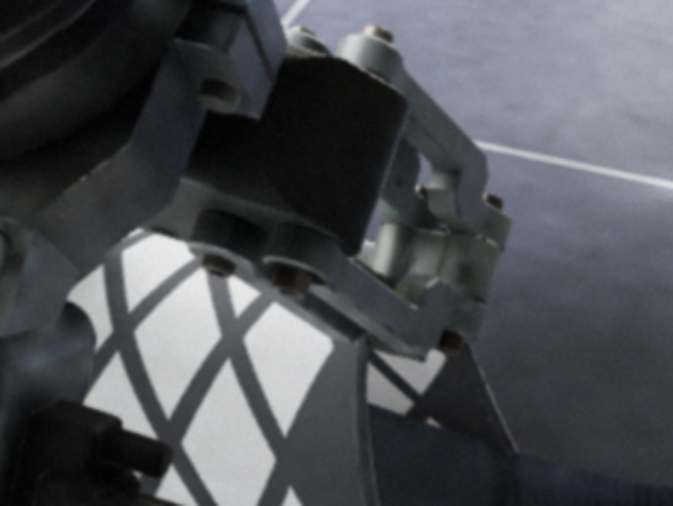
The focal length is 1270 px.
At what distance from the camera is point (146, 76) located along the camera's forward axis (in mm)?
144

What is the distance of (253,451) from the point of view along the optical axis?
0.809ft

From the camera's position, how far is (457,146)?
0.207 metres

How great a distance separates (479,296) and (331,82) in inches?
2.14

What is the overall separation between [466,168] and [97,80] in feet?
0.287

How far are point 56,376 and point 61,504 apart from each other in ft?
0.056

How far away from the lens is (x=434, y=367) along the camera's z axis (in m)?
0.305

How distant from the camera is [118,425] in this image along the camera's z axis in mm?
157

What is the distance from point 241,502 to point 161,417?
0.076ft

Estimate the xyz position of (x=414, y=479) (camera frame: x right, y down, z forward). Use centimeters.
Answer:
(1.9, 5.4, 30.6)

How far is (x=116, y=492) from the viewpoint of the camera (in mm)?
151

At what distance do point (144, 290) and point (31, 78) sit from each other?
147 millimetres

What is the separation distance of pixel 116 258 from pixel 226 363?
0.042 m

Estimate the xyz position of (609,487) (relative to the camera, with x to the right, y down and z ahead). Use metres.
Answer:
(0.064, 0.055, 0.297)

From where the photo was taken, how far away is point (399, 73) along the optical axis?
190mm

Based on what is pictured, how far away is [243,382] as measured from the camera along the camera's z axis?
25.1 centimetres

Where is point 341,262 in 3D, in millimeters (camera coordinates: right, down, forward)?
(1, 1, 184)

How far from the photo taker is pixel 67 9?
11.6cm
